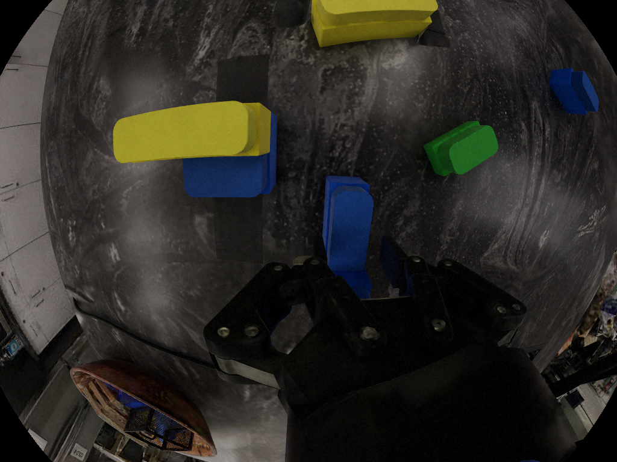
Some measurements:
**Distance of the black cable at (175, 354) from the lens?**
295 mm

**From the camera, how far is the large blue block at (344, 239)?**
170 mm

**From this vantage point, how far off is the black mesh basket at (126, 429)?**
240 mm

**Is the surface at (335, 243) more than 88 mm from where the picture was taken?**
Yep

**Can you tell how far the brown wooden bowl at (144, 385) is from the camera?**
270 mm

